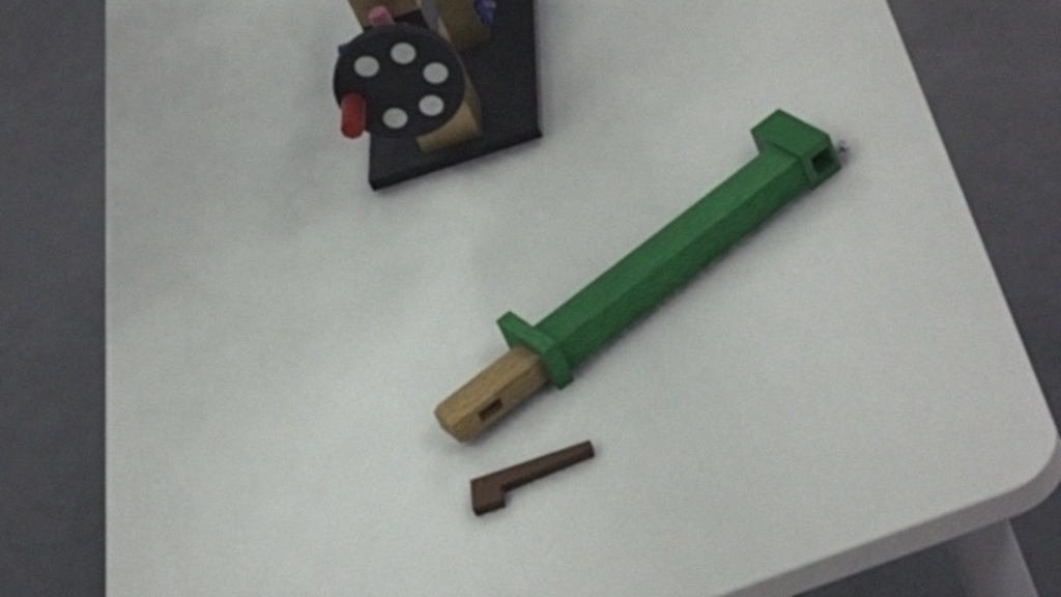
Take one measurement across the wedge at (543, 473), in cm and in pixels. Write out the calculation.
Real size ~ 7.7 cm
Edges: (471, 499), (590, 458)
Apparent size = sqrt((590 - 471)**2 + (499 - 458)**2) = 126 px
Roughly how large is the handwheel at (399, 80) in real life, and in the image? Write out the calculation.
Real size ~ 9.0 cm
Edges: (332, 80), (465, 80)
Apparent size = 465 - 332 = 133 px
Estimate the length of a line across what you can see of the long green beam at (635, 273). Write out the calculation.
Real size ~ 31.8 cm
Edges: (438, 422), (825, 132)
Apparent size = sqrt((825 - 438)**2 + (422 - 132)**2) = 484 px
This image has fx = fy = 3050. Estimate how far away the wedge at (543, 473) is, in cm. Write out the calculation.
Distance from the camera = focal length * real size / apparent size = 3050 * 7.7 / 126 = 186.4 cm
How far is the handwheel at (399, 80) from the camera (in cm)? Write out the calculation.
Distance from the camera = focal length * real size / apparent size = 3050 * 9.0 / 133 = 206.4 cm
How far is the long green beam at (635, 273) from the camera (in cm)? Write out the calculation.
Distance from the camera = focal length * real size / apparent size = 3050 * 31.8 / 484 = 200.4 cm
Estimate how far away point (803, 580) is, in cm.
175.1
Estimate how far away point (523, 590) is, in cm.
181.3
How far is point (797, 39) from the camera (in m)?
2.134
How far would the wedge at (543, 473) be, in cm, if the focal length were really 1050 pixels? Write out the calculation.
Distance from the camera = focal length * real size / apparent size = 1050 * 7.7 / 126 = 64.2 cm
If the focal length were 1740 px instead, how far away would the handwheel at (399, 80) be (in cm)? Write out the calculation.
Distance from the camera = focal length * real size / apparent size = 1740 * 9.0 / 133 = 117.7 cm
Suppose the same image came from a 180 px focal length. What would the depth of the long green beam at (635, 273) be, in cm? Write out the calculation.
Distance from the camera = focal length * real size / apparent size = 180 * 31.8 / 484 = 11.8 cm
